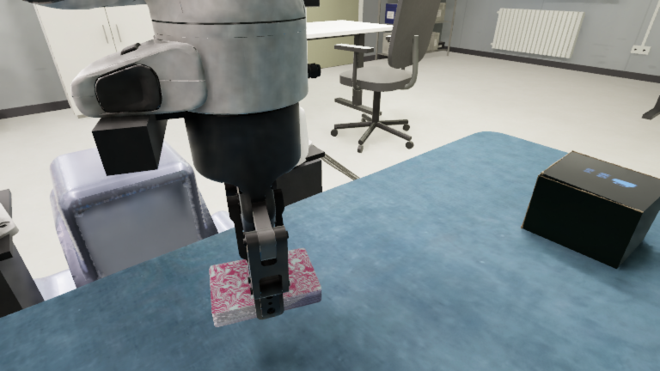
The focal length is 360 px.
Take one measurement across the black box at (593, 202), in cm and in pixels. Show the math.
True span: about 13.2 cm
Edges: (573, 250), (611, 163)
Apparent span = sqrt((611 - 573)^2 + (250 - 163)^2) = 95 px
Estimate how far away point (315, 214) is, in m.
0.542
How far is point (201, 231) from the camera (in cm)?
69.6
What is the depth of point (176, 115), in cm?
22.1
